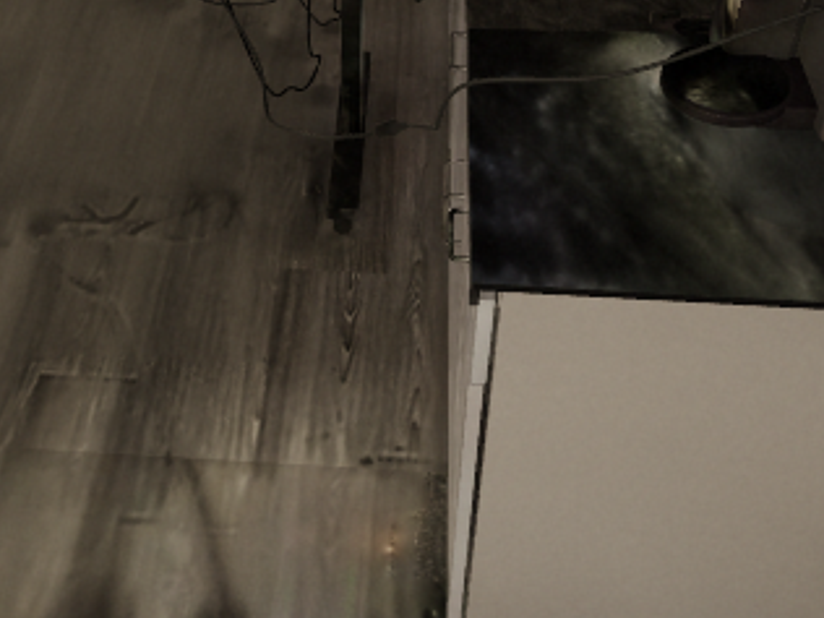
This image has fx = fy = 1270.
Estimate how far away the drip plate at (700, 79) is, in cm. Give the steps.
Real size ≈ 15.3 cm
Opposite edges: (667, 66), (786, 94)
Size in the image = √((786 - 667)² + (94 - 66)²) = 122 px
Distance from the camera = focal length · real size / size in the image = 1270 · 15.3 / 122 = 159.3 cm
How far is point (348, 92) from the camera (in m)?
2.836
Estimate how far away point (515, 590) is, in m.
1.864
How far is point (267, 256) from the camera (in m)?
2.747
